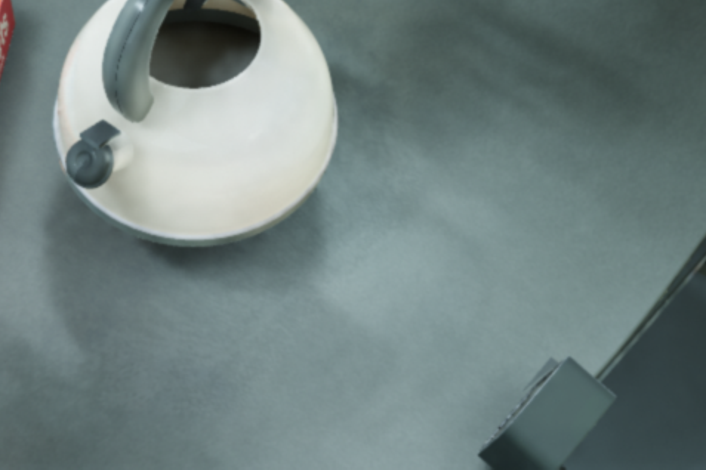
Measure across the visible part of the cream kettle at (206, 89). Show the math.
Actual size ≈ 12.0 cm
Endpoints: (56, 148), (319, 46)
Size in the image = √((319 - 56)² + (148 - 46)²) = 282 px
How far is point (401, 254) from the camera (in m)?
0.631
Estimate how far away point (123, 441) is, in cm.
58.2
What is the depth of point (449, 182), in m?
0.652
